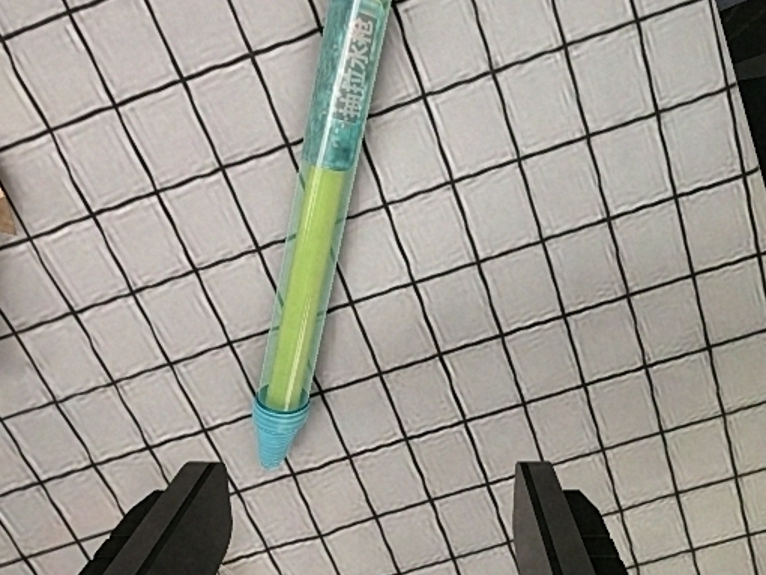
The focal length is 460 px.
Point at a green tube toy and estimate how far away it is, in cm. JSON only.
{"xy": [319, 218], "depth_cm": 22.2}
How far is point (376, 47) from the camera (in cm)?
21.2
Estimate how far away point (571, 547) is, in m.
0.075
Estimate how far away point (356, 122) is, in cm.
21.7
